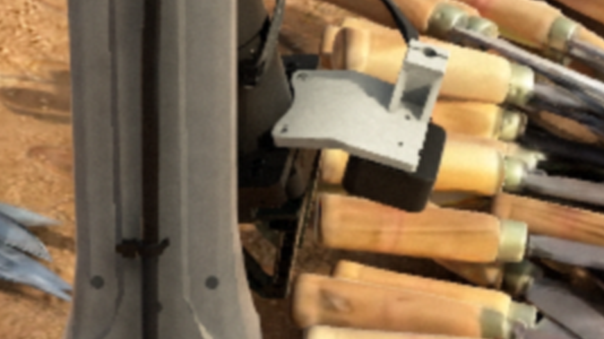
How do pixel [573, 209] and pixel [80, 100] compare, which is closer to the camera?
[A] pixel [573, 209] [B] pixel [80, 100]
B
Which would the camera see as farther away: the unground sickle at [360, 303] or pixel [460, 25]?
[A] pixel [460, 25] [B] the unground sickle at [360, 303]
A
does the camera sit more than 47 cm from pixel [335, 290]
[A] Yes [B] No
A
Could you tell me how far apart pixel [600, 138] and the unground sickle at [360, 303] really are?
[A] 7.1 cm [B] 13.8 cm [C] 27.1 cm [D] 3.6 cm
C
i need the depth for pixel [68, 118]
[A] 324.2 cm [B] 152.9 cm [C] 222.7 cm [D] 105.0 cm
D
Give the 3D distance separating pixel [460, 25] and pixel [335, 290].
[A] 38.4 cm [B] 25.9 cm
B
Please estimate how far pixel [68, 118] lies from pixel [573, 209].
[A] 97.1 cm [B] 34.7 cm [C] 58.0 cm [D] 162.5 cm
B
